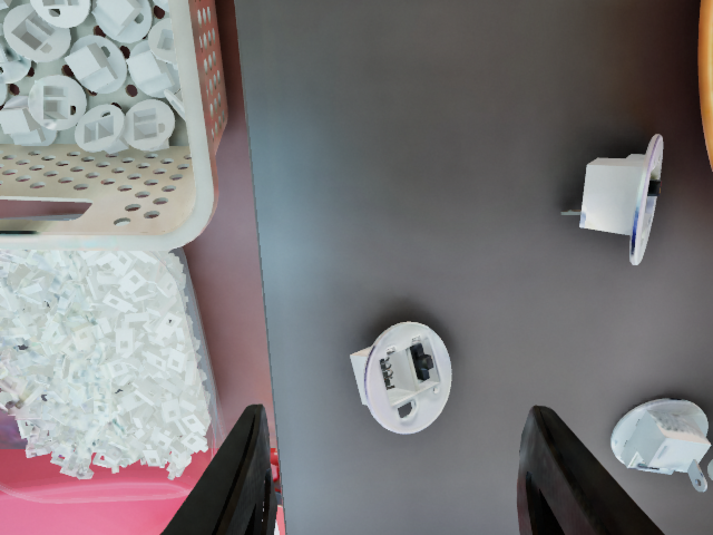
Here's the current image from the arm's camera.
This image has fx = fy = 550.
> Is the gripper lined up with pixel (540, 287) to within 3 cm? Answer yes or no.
no
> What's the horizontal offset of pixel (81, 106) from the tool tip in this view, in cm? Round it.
Looks like 18 cm left.
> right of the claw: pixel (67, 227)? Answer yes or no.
no
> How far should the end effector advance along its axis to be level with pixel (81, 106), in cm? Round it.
That'd be 26 cm.
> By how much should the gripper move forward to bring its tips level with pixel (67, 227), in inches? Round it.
Around 6 in to go.
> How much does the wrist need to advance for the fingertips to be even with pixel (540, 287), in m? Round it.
0.06 m ahead.
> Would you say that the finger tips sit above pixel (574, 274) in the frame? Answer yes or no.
No.
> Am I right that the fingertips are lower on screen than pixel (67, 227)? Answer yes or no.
Yes.
